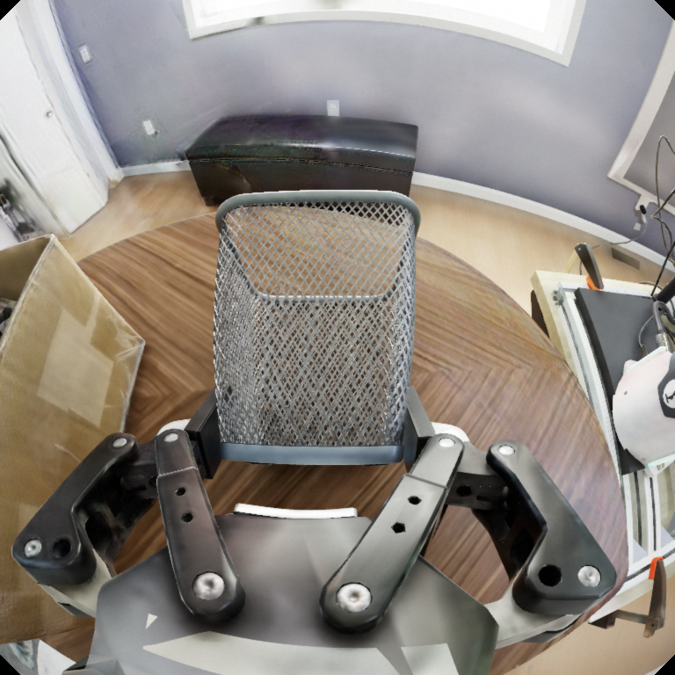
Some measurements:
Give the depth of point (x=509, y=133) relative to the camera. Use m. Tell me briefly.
Around 1.326 m.
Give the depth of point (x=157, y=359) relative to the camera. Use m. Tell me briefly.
Around 0.196 m.
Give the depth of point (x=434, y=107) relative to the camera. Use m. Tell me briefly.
Around 1.340 m.
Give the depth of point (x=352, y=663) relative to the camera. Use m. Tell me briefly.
Around 0.032 m.
